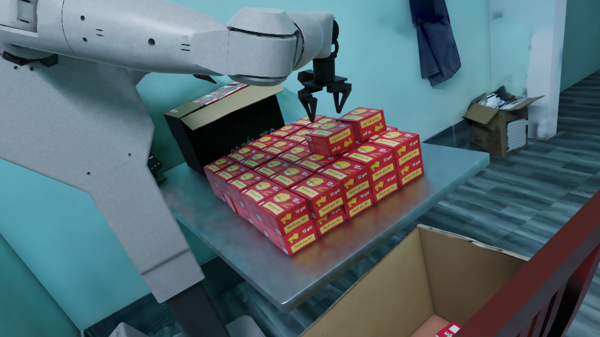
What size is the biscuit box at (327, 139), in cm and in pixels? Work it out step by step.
Physical size ≈ 14.6 cm
Endpoints: (309, 150), (352, 127)
Size in the image = sqrt((352 - 309)^2 + (150 - 127)^2) = 49 px
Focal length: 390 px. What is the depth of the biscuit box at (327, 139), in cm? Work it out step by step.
Distance = focal length * physical size / size in the image = 390 * 14.6 / 49 = 116.2 cm
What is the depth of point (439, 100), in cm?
251.8
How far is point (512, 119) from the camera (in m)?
2.39
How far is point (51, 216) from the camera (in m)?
1.75
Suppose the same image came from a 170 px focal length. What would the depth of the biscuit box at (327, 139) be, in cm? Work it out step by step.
Distance = focal length * physical size / size in the image = 170 * 14.6 / 49 = 50.7 cm
